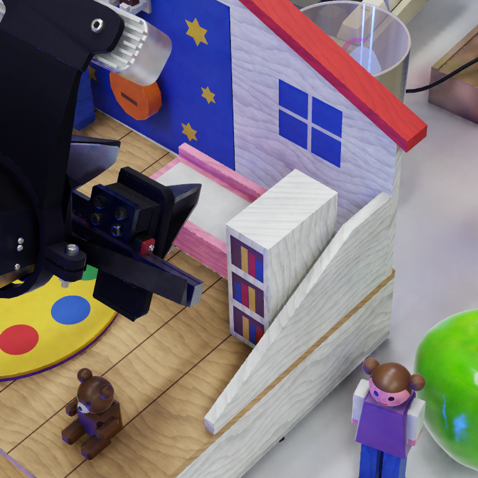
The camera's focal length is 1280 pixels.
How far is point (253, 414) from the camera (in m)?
0.614
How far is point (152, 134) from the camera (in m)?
0.737
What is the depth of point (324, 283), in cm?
60.7
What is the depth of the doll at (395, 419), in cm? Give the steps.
True size ≈ 3.4 cm
Edge pixels: (351, 417), (423, 421)
Size in the image = sqrt((423 - 351)^2 + (421 - 417)^2) = 72 px
Distance = focal length * true size / size in the image = 1280 * 3.4 / 72 = 60.4 cm
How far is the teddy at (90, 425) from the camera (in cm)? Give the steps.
True size ≈ 3.7 cm
Edge pixels: (81, 452), (107, 379)
Size in the image = sqrt((107 - 81)^2 + (452 - 379)^2) = 77 px
Distance = focal length * true size / size in the image = 1280 * 3.7 / 77 = 61.5 cm
